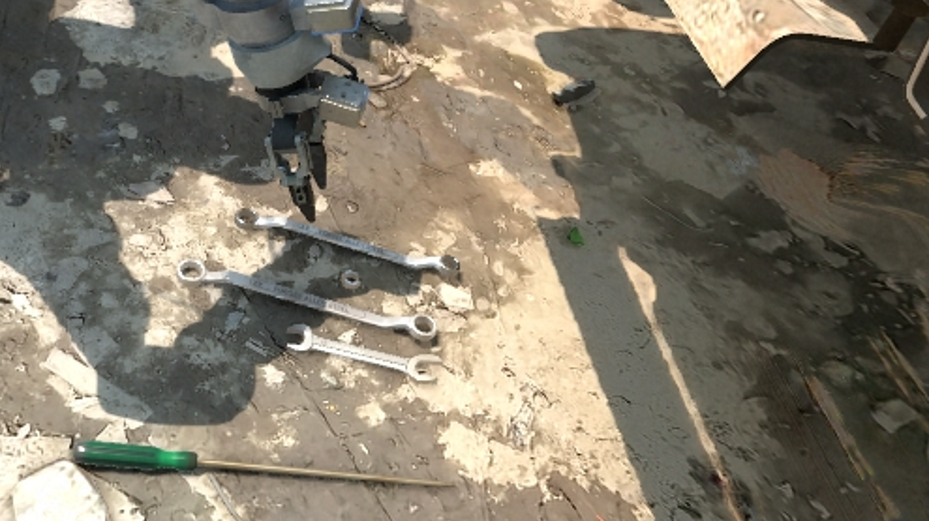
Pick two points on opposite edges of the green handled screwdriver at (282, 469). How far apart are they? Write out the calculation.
Actual size ≈ 35.8 cm
Edge pixels: (73, 450), (456, 485)
Size in the image = √((456 - 73)² + (485 - 450)²) = 385 px
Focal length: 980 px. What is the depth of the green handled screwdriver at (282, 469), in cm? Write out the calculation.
Depth = focal length × actual size / size in the image = 980 × 35.8 / 385 = 91.1 cm
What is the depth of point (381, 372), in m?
1.04
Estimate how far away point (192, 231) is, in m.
1.12
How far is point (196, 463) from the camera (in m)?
0.91
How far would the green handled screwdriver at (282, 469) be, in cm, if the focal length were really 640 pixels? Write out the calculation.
Depth = focal length × actual size / size in the image = 640 × 35.8 / 385 = 59.5 cm
